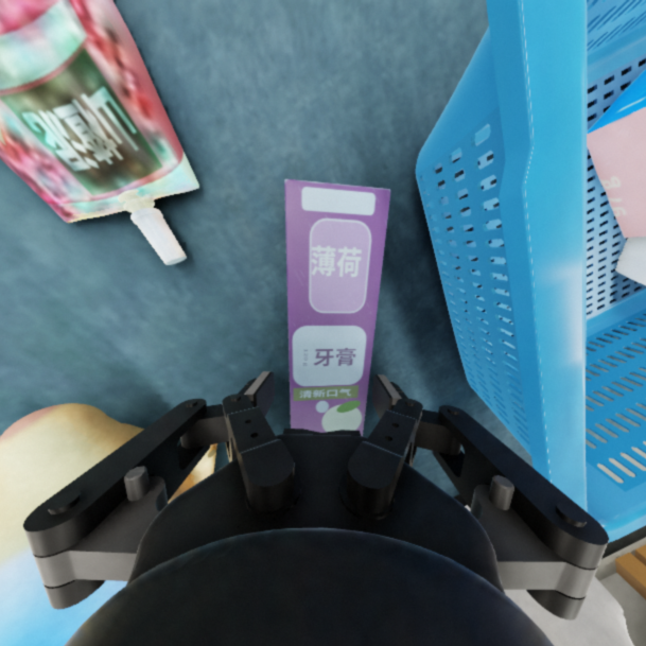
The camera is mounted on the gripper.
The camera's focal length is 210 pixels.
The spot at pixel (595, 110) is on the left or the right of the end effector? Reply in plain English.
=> To grasp the spot at pixel (595, 110), the jaws have to slide right.
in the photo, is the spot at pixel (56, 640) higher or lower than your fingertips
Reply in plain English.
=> The spot at pixel (56, 640) is lower in the photo.
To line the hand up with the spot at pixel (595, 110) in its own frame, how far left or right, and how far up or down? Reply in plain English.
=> In gripper coordinates, pointing the fingers straight at the spot at pixel (595, 110) calls for a shift of 0.180 m right and 0.183 m up.
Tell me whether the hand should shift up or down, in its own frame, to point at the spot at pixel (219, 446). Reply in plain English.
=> For pointing at the spot at pixel (219, 446), the required vertical shift in gripper coordinates is down.
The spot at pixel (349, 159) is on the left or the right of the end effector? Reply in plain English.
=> To grasp the spot at pixel (349, 159), the jaws have to slide right.
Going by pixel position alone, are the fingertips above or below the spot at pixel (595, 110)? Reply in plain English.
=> The fingertips appear below the spot at pixel (595, 110) in the picture.
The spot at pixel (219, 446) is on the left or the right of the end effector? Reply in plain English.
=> To grasp the spot at pixel (219, 446), the jaws have to slide left.
